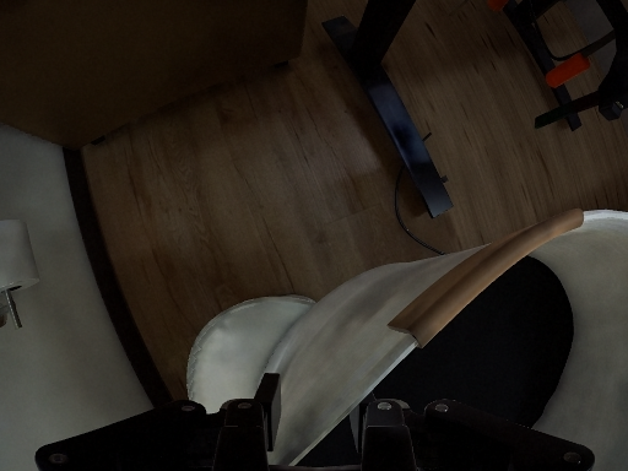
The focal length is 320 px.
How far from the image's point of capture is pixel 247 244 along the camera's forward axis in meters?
0.872

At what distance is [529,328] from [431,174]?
2.057 ft

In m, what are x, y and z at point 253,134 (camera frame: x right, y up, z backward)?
(-0.172, 0.287, -0.869)

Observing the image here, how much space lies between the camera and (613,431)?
0.203 meters

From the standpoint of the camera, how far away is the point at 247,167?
869 mm

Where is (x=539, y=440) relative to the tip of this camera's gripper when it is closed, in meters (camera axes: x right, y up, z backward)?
(0.057, 0.020, 0.082)

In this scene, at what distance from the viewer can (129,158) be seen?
32.88 inches

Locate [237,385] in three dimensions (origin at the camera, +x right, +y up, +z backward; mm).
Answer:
(-116, -228, -440)

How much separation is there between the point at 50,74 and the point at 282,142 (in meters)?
0.625

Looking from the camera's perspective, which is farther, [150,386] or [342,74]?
[342,74]

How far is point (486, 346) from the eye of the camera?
25.0 cm

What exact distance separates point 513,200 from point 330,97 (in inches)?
27.51

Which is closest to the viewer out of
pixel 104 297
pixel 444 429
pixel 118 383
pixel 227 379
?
pixel 444 429

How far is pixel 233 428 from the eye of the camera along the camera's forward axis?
0.070 meters

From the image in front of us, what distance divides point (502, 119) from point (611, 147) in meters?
0.745

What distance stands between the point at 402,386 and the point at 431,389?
25 mm

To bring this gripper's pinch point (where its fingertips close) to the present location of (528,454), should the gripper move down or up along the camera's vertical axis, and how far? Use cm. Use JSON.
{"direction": "up", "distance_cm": 2.0}

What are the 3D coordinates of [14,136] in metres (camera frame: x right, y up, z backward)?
(-0.719, 0.237, -0.502)

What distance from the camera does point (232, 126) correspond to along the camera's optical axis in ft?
2.832

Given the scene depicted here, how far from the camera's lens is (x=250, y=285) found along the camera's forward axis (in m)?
0.874

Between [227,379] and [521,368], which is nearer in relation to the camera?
[521,368]

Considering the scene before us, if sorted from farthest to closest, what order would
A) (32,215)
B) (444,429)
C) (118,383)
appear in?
(118,383), (32,215), (444,429)

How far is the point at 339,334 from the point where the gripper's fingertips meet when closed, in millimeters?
78

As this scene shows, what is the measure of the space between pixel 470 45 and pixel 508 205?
0.596 meters

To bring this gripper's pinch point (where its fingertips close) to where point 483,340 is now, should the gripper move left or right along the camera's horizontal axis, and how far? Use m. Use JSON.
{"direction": "right", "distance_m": 0.154}

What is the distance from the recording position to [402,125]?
0.822 meters
